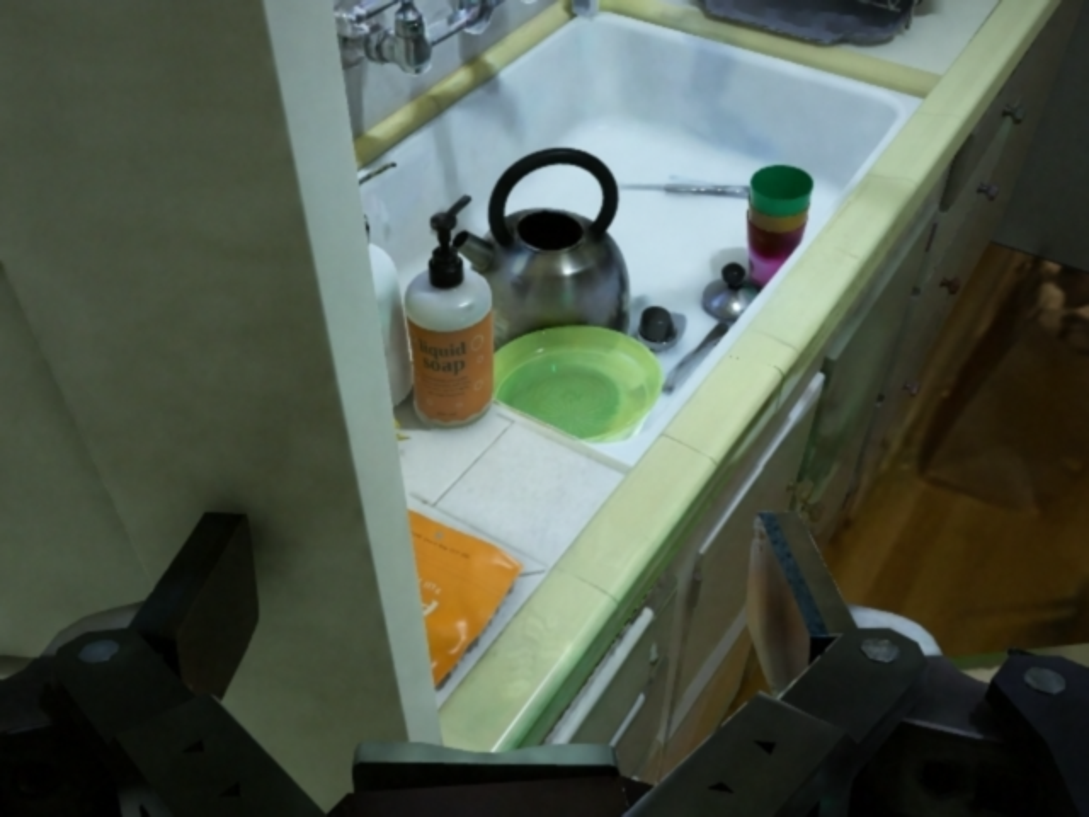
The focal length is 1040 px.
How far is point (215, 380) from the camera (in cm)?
15.2
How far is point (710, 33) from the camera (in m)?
1.374
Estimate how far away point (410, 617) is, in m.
0.221
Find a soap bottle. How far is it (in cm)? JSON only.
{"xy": [439, 368], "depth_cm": 80.2}
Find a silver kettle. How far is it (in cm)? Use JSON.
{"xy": [567, 259], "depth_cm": 108.9}
